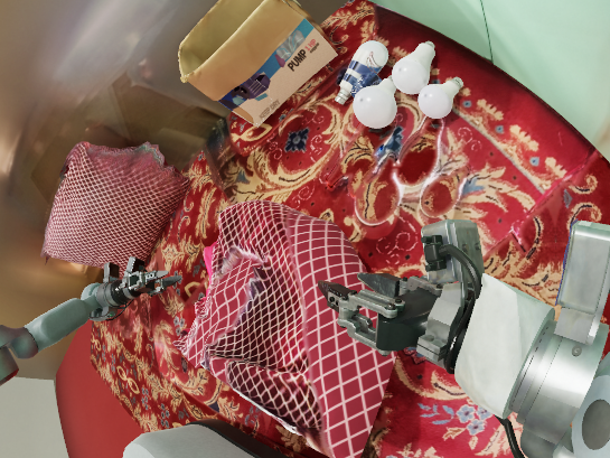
Q1. What's the z-distance of the brown cardboard box located at [223, 48] from the camera? (Unit: centimeters)
A1. 48.1 centimetres

Q2. Say which is nearer to the lens: the red cushion located at [113, 206] or the medium white bulb located at [415, 67].
A2. the medium white bulb

Q3. Estimate depth: the small white bulb located at [437, 106]. (Unit: centimeters)
A3. 41.8 centimetres

Q4. Need depth of the large round white bulb located at [379, 114] from the camera. (Unit: centimeters)
A4. 46.7 centimetres

Q5. Tell me if point [527, 327] is farther away than point [308, 314]. Yes or no?
A5. no

Q6. Give me the direct distance from the large round white bulb located at [379, 114] to the brown cardboard box located at [223, 48]. (Unit: centimeters)
A6. 32.4 centimetres

Q7. Estimate the camera's range to point [278, 311]. (Unit: centimeters)
A7. 42.3 centimetres

